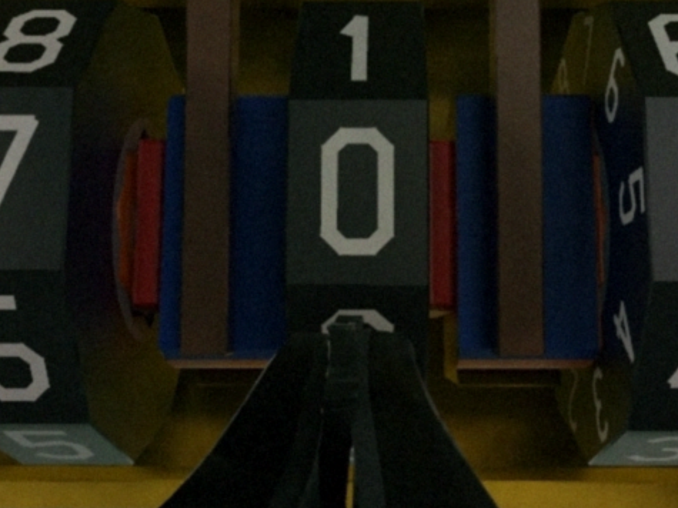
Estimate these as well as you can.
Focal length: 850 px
[request] In the actual world, the dial at [340, 107] is how far from the brown forked bar at [209, 296]?
[reply] 30 millimeters
[request] How far from the camera would you say point [244, 424] is?
[reply] 62 millimeters
[request] does the dial at [340, 107] exceed 40 millimeters in distance from the camera
[reply] Yep
[request] What's the distance to the brown forked bar at [209, 296] from the camera position?
[reply] 109 millimeters
